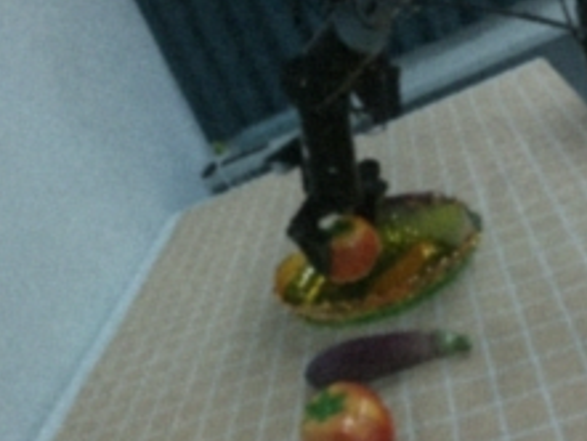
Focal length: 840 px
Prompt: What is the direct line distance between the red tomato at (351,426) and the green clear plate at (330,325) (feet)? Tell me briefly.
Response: 0.8ft

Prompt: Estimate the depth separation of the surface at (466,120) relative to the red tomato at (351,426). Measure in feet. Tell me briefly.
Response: That's about 2.6ft.

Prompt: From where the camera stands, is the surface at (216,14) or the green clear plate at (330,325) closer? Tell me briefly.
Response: That would be the green clear plate at (330,325).

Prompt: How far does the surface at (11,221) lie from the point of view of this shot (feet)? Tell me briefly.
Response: It's 4.0ft away.

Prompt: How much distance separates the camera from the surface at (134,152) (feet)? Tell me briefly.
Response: The surface at (134,152) sits about 5.7ft away.

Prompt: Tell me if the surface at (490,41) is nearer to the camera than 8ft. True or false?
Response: True.

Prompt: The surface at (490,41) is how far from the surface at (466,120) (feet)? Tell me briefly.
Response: Close to 2.2ft.

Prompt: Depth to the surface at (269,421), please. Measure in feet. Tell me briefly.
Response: Roughly 2.8ft.

